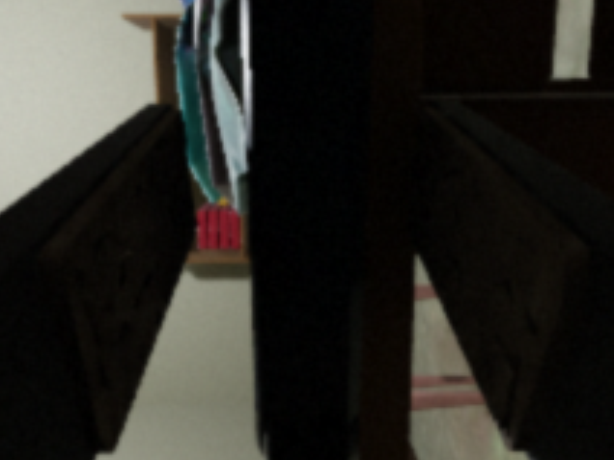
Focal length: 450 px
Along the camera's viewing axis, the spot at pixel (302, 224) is 5.6 cm out.
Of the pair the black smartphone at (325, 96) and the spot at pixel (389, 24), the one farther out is the spot at pixel (389, 24).
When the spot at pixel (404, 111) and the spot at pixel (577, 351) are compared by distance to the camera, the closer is the spot at pixel (577, 351).
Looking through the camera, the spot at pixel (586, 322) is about 3.9 cm away.
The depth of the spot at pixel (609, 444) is 3.8 cm.
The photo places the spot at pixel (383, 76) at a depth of 9.9 cm.
